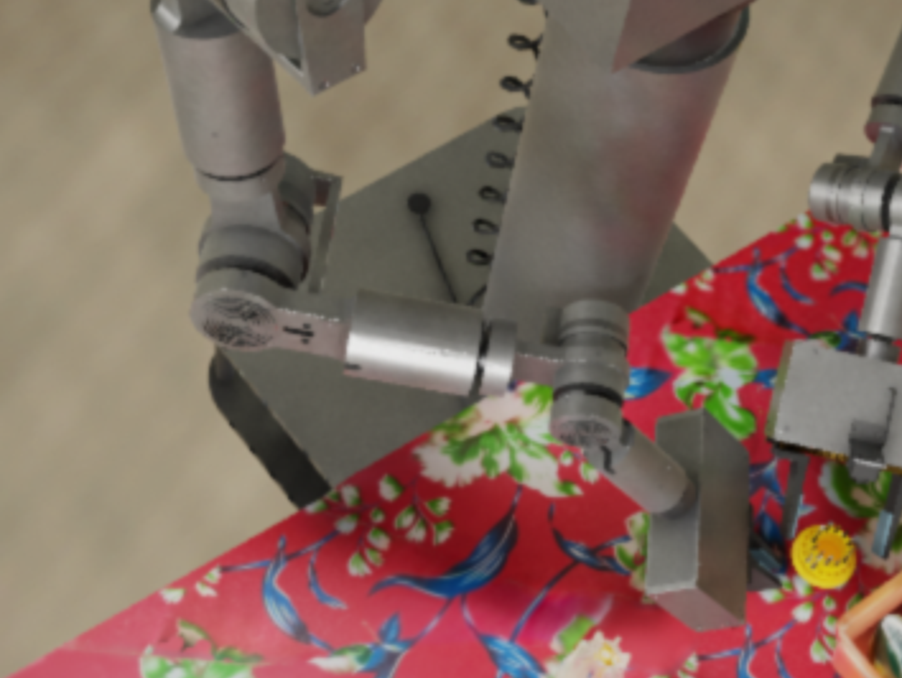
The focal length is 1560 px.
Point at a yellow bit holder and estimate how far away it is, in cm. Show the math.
Position in the image: (819, 546)
Edge pixels: (792, 555), (856, 555)
Apparent span = 856 − 792 = 64 px
True span ≈ 5.4 cm
Depth = focal length × true span ÷ apparent span = 1560 × 5.4 ÷ 64 = 131.6 cm
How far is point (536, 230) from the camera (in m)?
1.417
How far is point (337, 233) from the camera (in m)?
1.790
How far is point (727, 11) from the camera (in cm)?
114.4
